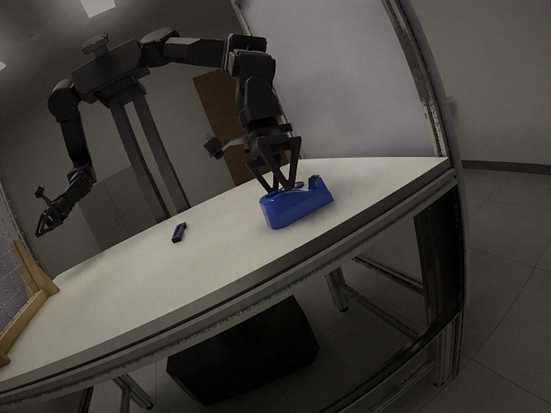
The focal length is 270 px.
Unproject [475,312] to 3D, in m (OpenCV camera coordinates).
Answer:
(0.823, 0.439, 0.849)

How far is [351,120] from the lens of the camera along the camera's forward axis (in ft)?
2.367

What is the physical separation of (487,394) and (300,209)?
86.8 cm

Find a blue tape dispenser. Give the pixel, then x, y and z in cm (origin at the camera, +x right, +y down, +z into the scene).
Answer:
[300, 205], at (4.1, -0.2, 43.8)

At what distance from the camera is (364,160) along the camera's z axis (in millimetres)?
656

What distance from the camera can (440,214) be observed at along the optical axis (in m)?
0.473

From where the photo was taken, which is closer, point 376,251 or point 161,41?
point 161,41

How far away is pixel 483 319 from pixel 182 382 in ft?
3.947

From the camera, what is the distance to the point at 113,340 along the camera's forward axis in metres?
0.280

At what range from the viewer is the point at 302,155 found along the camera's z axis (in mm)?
1098

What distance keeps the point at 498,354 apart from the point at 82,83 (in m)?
1.721

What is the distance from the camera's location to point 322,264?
36.1 cm

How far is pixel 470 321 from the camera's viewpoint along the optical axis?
0.827 metres

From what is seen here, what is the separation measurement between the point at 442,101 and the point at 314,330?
1110 mm

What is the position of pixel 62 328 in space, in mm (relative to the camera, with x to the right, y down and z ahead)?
(-381, 218, 345)

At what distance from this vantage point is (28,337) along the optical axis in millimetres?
345

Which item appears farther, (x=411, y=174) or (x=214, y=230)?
(x=214, y=230)

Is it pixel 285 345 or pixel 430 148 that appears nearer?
pixel 430 148
